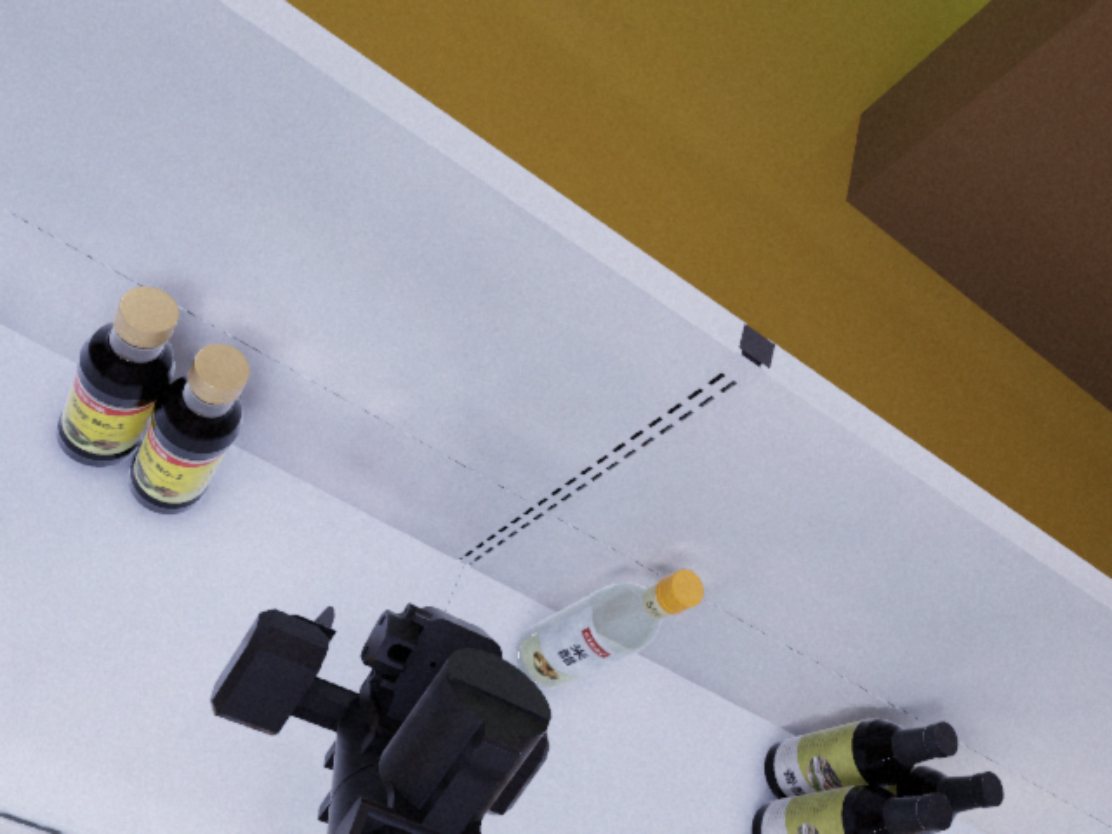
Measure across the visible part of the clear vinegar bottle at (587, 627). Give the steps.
True size ≈ 6.4 cm
Endpoints: (575, 602), (606, 665)
Apparent size = √((606 − 575)² + (665 − 602)²) = 70 px
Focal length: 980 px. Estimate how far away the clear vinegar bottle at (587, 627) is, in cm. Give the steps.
Depth = focal length × true size ÷ apparent size = 980 × 6.4 ÷ 70 = 89.6 cm
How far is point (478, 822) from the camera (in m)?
0.46
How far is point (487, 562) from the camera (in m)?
0.98
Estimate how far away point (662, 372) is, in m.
0.69
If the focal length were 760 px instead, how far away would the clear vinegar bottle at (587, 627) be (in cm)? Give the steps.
Depth = focal length × true size ÷ apparent size = 760 × 6.4 ÷ 70 = 69.5 cm
